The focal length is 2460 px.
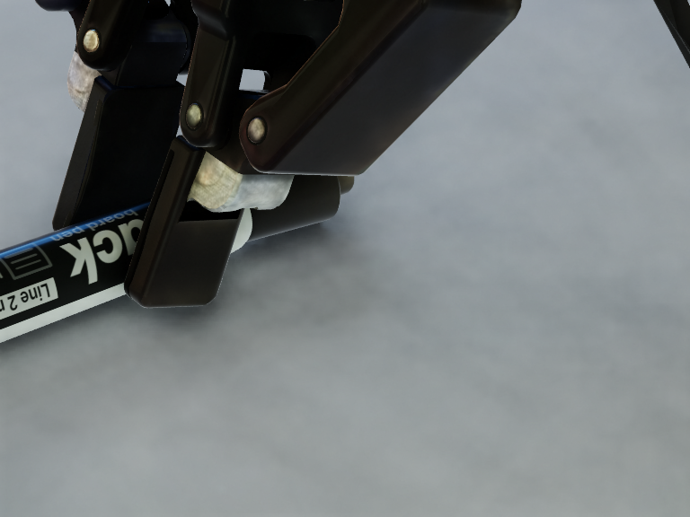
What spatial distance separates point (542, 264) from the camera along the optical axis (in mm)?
547

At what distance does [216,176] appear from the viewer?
19.41 inches

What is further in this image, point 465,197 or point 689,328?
point 465,197

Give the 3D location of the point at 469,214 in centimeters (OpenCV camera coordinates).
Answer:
(2.8, -1.0, 56.2)

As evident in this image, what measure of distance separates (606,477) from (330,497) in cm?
5.6

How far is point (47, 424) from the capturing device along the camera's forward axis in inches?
19.19

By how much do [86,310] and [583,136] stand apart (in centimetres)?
14.0

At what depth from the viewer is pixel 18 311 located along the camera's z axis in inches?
19.69

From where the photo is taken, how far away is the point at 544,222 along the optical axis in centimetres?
56.2

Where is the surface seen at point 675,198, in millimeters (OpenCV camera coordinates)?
(77, -14, 574)

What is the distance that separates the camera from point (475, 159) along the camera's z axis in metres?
0.58

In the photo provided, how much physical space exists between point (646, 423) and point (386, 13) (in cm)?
10.7

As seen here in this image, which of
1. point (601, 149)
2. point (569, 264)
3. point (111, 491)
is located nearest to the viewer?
point (111, 491)

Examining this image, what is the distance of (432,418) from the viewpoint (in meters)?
0.50

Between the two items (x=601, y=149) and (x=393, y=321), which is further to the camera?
(x=601, y=149)

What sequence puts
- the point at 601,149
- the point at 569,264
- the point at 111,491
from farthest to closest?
1. the point at 601,149
2. the point at 569,264
3. the point at 111,491

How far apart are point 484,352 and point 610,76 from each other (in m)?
0.13

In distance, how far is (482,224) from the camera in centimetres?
55.9

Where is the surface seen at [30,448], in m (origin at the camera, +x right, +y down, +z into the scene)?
(-0.061, 0.037, 0.481)

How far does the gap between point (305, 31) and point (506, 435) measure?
9.0cm

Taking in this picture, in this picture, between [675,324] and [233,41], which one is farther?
[675,324]

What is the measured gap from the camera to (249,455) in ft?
1.59

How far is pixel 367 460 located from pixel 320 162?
59mm
